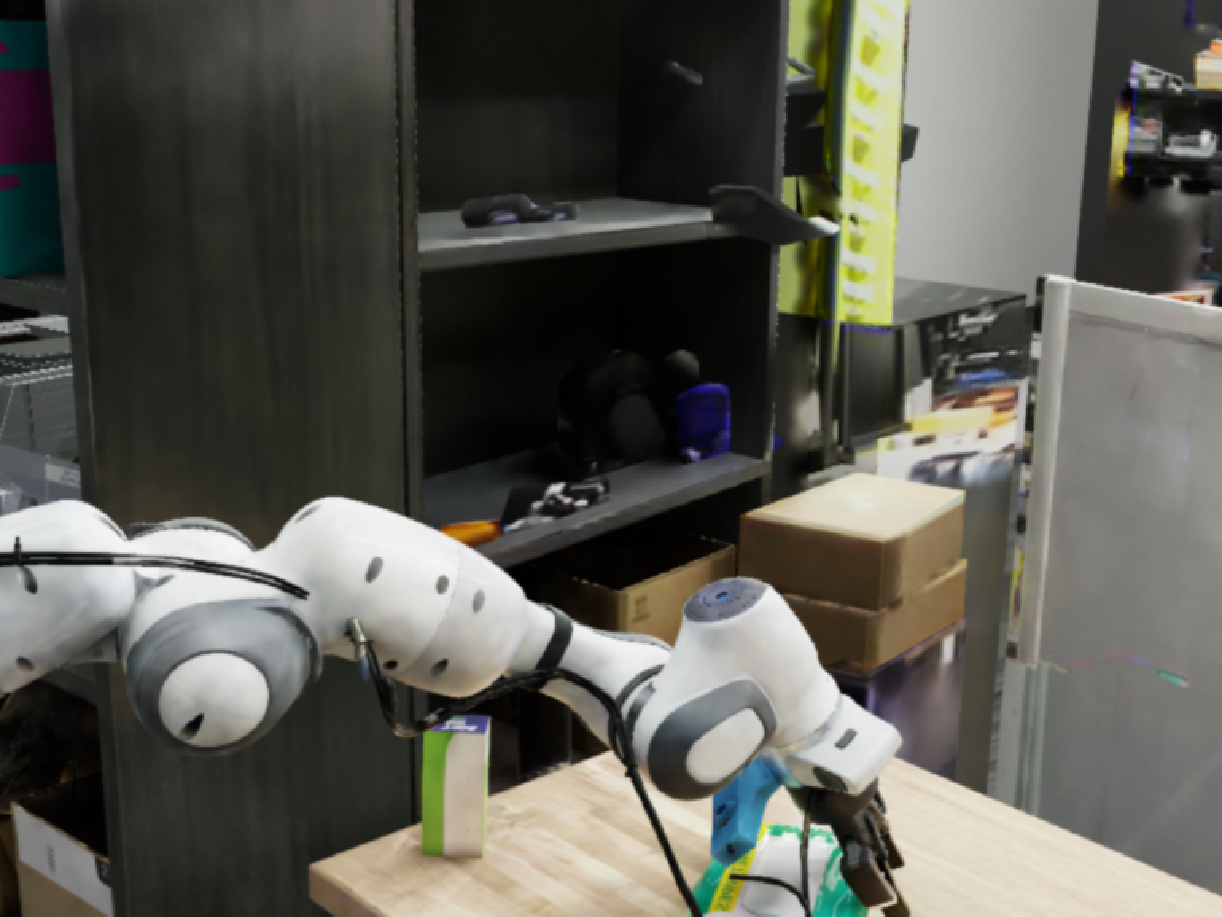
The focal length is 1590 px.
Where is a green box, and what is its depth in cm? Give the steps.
Position in the image: (444, 795)
Edges: (421, 784), (488, 787)
Apparent span = √((488 - 421)² + (787 - 784)²) = 67 px
Actual span ≈ 6.1 cm
Distance from the camera = focal length × actual span / apparent span = 1590 × 6.1 / 67 = 144.8 cm
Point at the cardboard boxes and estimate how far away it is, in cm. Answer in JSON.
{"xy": [864, 546], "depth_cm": 224.8}
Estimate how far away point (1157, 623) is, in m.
2.430
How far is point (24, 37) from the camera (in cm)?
148.6
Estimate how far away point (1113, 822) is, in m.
2.556
